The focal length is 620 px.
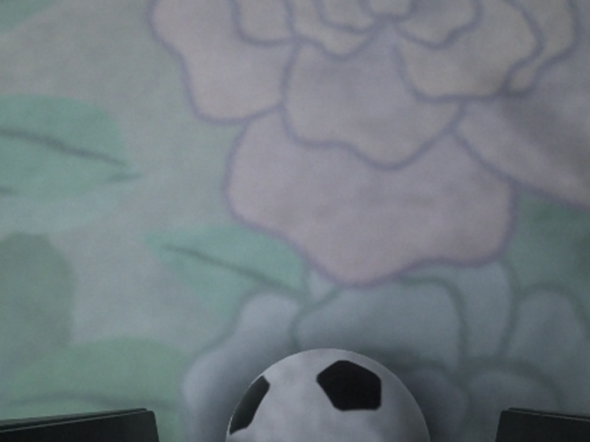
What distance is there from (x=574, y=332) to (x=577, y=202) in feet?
0.09

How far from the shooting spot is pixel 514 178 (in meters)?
0.13

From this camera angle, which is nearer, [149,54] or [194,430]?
[194,430]

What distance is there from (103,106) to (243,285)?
0.05 metres

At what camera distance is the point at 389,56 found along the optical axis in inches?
5.58

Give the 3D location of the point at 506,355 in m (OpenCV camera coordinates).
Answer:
(0.044, 0.028, 0.125)

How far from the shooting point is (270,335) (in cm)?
12.8

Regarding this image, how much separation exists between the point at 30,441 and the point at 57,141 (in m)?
0.09

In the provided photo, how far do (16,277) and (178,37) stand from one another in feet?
0.21

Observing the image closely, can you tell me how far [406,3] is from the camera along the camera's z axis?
5.73 inches

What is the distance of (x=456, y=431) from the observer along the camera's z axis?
12.3cm

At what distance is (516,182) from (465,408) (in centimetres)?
4.9

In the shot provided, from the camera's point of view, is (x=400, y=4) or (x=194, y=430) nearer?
(x=194, y=430)

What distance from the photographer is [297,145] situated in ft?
0.45

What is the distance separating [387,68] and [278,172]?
0.115 ft

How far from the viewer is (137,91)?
143 mm

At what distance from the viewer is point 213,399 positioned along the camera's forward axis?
0.413 ft

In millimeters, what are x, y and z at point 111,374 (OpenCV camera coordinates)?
(-38, 32, 128)

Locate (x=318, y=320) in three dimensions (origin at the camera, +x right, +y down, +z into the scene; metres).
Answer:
(0.005, 0.021, 0.129)

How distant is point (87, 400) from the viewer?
127 millimetres
